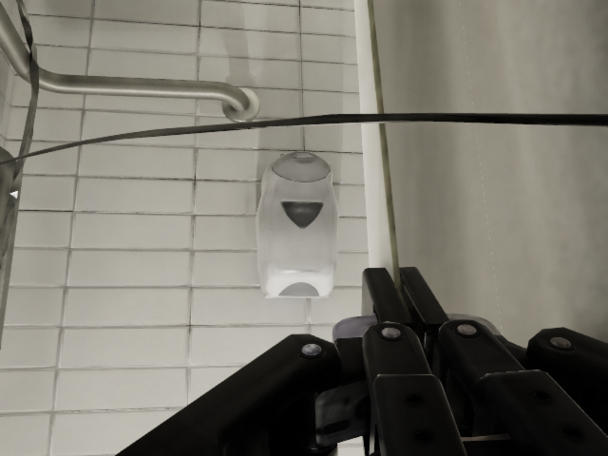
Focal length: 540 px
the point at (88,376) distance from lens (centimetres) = 97.6
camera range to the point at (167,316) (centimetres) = 102.7
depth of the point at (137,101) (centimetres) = 114.5
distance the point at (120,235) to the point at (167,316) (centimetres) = 18.7
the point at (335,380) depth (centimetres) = 11.2
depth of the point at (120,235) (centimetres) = 105.8
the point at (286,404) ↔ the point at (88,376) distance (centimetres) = 98.3
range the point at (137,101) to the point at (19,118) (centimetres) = 23.3
